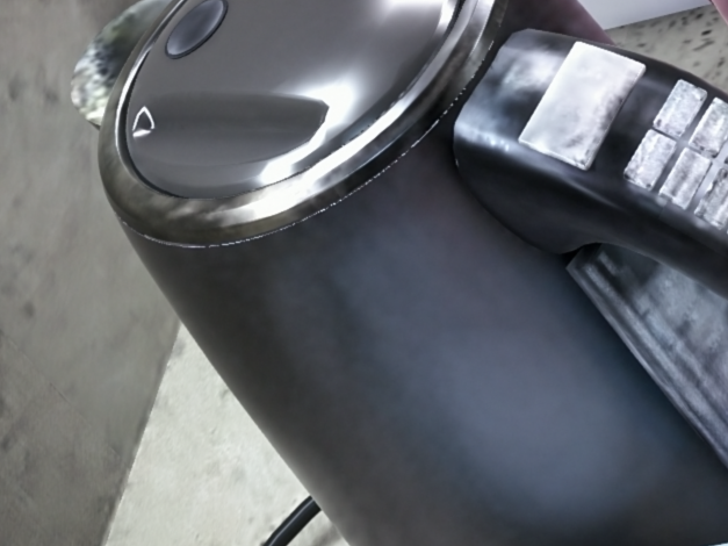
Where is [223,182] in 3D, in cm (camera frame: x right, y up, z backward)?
(-3.5, 2.2, -88.7)

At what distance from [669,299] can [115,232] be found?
369mm

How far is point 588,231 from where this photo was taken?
862mm

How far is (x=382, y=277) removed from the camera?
0.88m

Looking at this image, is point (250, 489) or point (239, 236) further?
point (250, 489)

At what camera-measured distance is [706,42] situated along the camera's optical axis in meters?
1.22

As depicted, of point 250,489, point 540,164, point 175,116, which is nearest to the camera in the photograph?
point 540,164

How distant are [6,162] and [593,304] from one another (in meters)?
0.35

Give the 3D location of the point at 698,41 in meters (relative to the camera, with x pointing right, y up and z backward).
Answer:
(0.114, 0.079, -1.219)

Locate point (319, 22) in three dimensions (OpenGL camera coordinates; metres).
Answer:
(-0.011, 0.063, -0.898)

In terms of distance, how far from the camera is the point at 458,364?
89.8 cm

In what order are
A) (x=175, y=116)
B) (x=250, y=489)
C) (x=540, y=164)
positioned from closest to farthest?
(x=540, y=164) < (x=175, y=116) < (x=250, y=489)

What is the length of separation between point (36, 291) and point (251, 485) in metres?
0.10

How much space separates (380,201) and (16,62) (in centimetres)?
36.6

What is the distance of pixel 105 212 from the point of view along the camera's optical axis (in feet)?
4.07

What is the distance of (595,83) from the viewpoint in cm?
86.2

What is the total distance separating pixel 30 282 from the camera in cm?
119.9

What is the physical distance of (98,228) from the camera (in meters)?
1.24

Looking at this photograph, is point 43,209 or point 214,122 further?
point 43,209

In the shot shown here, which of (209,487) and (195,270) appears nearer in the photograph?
(195,270)

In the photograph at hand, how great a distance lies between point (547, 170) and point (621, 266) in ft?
0.18

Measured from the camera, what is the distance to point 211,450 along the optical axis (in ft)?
3.99

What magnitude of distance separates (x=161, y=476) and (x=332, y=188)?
36.8 cm
